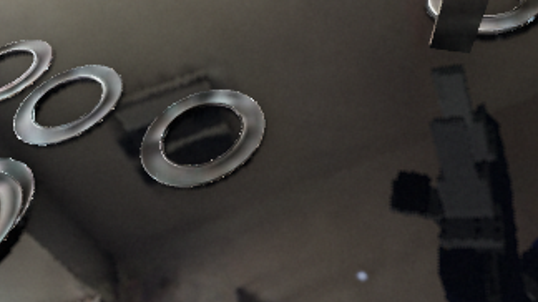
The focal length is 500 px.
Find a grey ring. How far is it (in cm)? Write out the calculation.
Location: (253, 112)
Opposite edges: (144, 167), (260, 109)
Apparent size = sqrt((260 - 144)^2 + (167 - 109)^2) = 130 px
Real size ≈ 6.6 cm
Distance = focal length * real size / apparent size = 500 * 6.6 / 130 = 25.4 cm
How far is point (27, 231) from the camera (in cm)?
23.7
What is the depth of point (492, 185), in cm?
21.0
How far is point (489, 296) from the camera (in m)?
0.18
